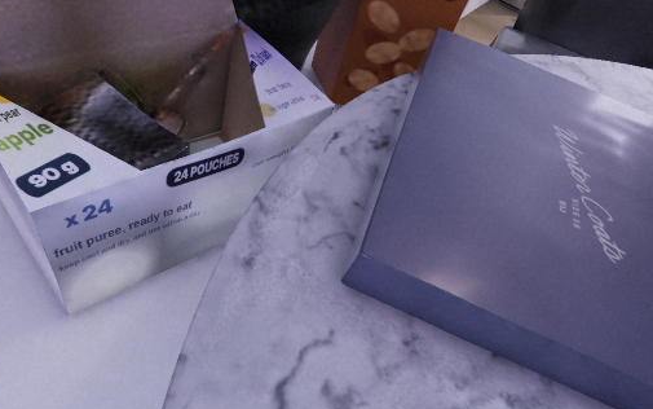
Please report the distance between the lens and the surface at (524, 317). Tell me briefly.
24.9 cm from the camera.

Taking depth into account, what's the distance between the dark blue box lid near (648, 322) and the surface at (524, 317)? Tell me briefly.
Looks like 8.4 cm.

Which of the surface at (431, 209) and the surface at (215, 49) is at the front, depth-wise? Tell me briefly.
The nearer one is the surface at (431, 209).

Tell me the distance from the viewpoint to the dark blue box lid near (648, 322). Tell me briefly.
Approximately 27.9 cm.

What's the range from the camera to the surface at (272, 65)? Tell me briefly.
It's 39.9 cm away.

What's the distance to the surface at (578, 291) from the camera position? Tell me briefly.
Depth: 27.6 cm.

